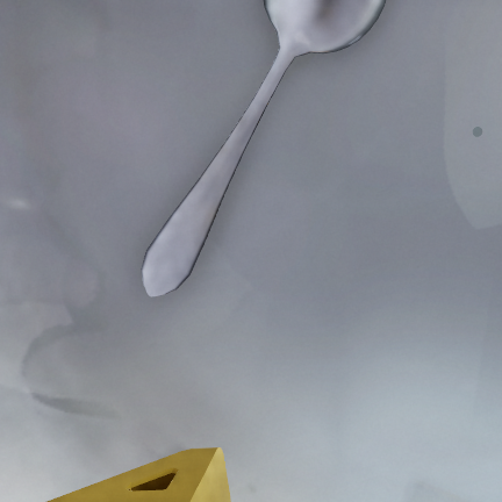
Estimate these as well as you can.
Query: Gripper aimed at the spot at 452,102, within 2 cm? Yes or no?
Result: No.
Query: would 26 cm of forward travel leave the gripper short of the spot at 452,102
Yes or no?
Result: No.
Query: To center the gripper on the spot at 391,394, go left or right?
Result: right
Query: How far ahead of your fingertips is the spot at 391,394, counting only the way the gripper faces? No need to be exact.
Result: 15 cm ahead.
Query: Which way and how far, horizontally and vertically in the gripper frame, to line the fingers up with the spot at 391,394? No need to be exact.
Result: The gripper should go 2 cm to the right and 12 cm down.
